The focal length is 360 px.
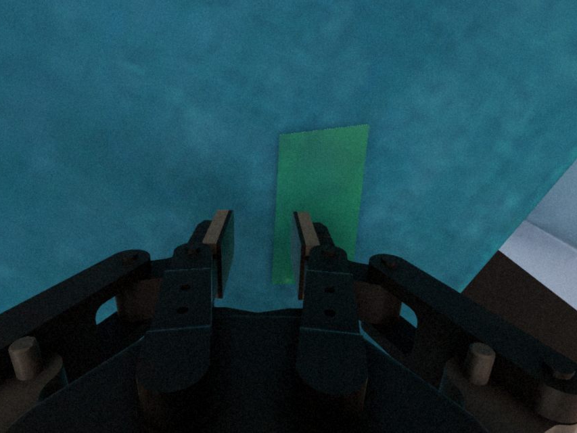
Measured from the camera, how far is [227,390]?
0.065 metres

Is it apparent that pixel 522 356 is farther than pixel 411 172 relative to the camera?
No

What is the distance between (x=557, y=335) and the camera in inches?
10.52

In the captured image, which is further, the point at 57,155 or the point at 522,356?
the point at 57,155

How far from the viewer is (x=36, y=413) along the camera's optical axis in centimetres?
5.8

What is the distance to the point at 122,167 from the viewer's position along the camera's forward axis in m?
0.184

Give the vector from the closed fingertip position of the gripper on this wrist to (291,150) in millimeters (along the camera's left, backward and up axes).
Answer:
(-13, -27, 42)

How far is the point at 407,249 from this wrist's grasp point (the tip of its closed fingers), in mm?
94

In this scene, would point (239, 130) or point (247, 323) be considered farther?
point (239, 130)

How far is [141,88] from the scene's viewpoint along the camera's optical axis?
6.71 inches

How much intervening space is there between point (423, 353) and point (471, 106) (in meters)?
0.134

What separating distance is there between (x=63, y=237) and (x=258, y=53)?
0.479ft

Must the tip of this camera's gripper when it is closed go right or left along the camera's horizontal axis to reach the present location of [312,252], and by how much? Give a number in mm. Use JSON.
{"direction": "right", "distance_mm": 19}

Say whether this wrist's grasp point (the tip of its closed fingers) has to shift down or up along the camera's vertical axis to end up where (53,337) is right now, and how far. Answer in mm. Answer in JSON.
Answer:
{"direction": "down", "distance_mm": 19}

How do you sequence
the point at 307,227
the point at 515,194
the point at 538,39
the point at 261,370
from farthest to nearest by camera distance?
the point at 515,194
the point at 538,39
the point at 307,227
the point at 261,370

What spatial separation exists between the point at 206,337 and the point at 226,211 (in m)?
0.090

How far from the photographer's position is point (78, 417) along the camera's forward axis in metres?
0.058

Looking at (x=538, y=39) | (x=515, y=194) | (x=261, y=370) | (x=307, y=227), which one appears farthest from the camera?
(x=515, y=194)

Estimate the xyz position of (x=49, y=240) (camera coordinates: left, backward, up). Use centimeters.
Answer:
(13.6, -19.7, -1.4)

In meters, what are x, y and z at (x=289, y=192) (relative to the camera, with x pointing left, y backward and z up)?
(0.000, -0.190, 0.013)

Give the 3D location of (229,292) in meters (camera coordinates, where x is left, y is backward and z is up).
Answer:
(0.035, -0.213, -0.045)

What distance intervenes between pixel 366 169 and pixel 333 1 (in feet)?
0.260

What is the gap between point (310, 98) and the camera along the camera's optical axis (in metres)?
0.175

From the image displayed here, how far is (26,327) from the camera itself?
7.6 cm

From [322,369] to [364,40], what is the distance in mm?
154

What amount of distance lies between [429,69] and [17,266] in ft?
0.810

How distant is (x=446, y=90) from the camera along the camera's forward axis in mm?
176
